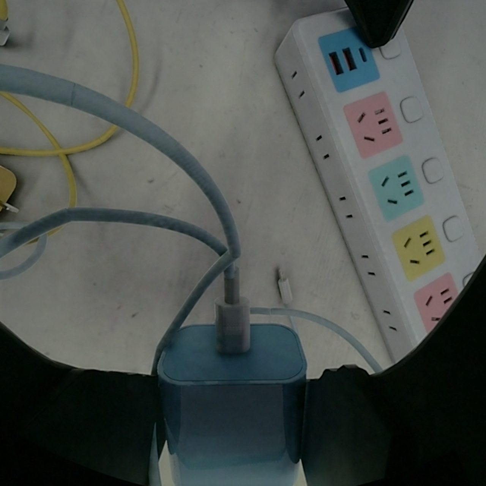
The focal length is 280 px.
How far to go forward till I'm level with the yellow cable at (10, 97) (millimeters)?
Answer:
78 millimeters
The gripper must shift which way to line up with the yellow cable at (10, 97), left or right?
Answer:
Left
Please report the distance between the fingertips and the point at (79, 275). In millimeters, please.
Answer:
110 millimeters
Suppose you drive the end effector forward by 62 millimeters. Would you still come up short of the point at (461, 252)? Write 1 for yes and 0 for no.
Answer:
1
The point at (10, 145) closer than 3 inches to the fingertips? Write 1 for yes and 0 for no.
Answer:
0
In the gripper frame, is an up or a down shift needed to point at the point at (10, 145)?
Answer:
Up
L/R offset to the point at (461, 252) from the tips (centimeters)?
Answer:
Right 15.3 centimeters
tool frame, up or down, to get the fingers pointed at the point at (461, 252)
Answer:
Up
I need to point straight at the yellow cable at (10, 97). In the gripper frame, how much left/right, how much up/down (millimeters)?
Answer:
Left 122 millimeters; up 110 millimeters
